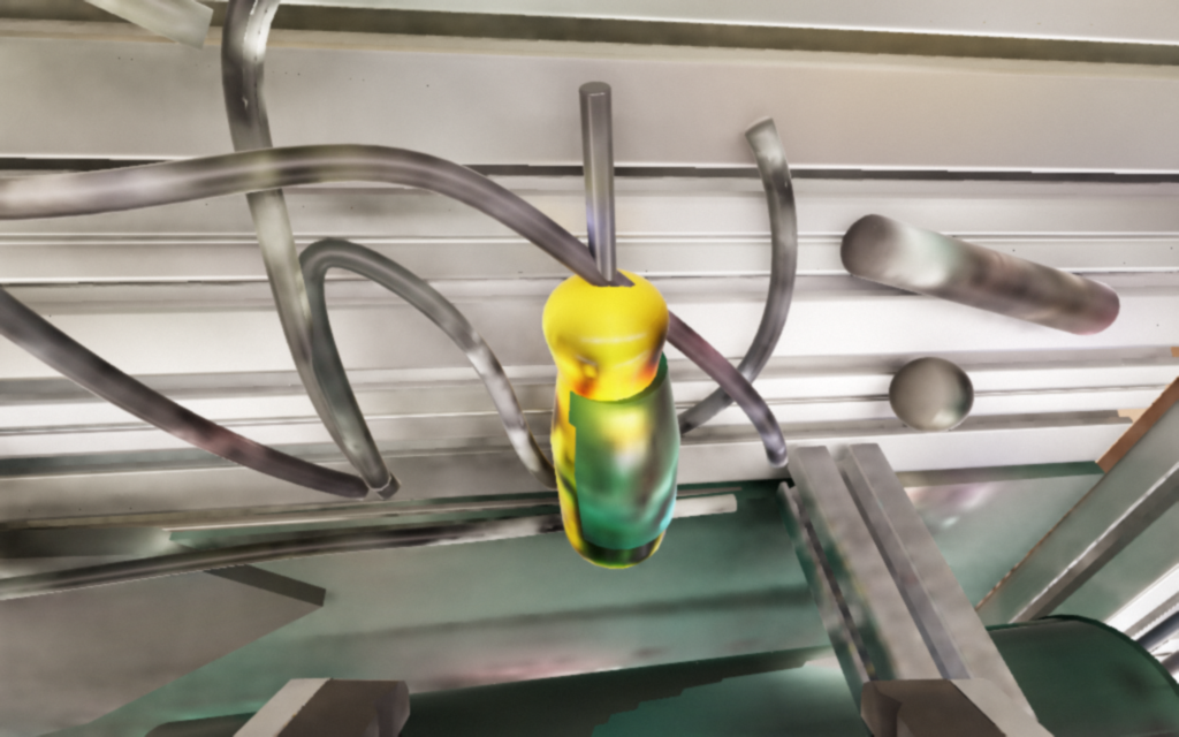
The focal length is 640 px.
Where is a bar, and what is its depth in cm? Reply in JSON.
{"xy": [996, 290], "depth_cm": 16.2}
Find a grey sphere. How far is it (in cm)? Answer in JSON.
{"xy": [919, 384], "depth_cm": 18.6}
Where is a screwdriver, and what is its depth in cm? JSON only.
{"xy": [625, 396], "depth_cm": 14.9}
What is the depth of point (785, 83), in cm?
13.4
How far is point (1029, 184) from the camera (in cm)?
16.9
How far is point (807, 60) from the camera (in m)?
0.14
